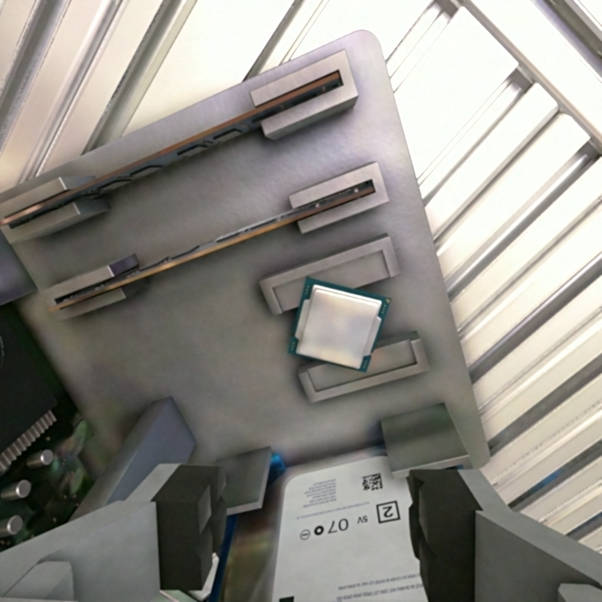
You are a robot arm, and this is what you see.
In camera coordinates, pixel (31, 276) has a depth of 7.1 in.
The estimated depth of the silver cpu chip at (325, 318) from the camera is 6.4 in.
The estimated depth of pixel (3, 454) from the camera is 5.9 in.
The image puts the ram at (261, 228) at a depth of 5.3 in.
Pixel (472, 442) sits 7.6 in from the camera.
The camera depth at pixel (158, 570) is 2.8 in.
